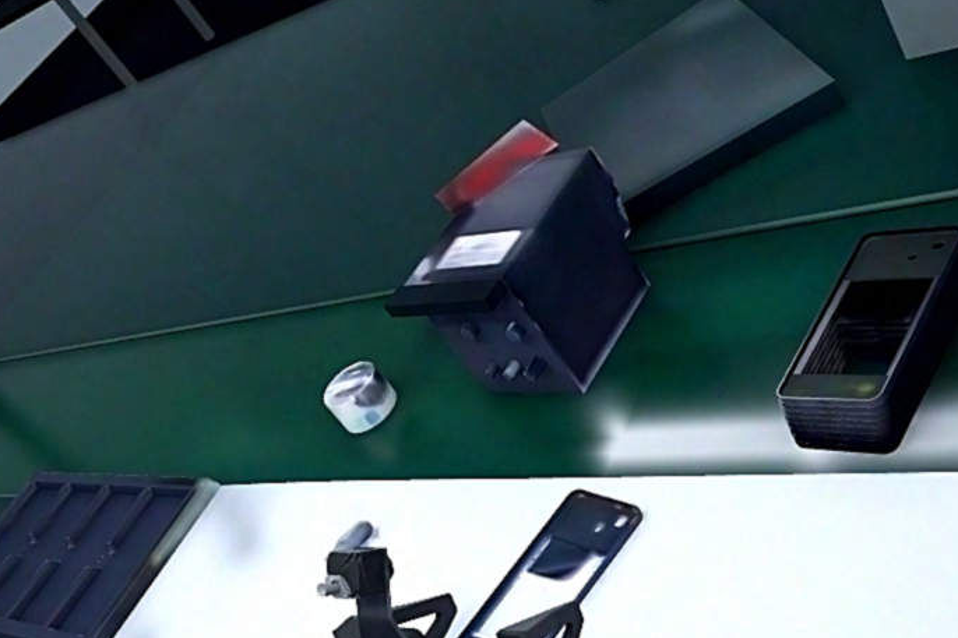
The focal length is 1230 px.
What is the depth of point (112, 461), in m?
1.526
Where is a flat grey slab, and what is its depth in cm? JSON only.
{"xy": [687, 123], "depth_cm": 121.5}
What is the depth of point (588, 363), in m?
1.065
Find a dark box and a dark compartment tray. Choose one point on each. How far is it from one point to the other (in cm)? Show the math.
Dark box: pixel (499, 264), depth ~ 100.6 cm
Dark compartment tray: pixel (108, 531), depth ~ 137.7 cm
Gap across the image ~ 48.5 cm
Depth gap = 137.7 - 100.6 = 37.1 cm
Total distance = sqrt(gap across the image**2 + depth gap**2) = sqrt(48.5**2 + 37.1**2) = 61.1 cm
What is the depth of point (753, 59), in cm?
122.9
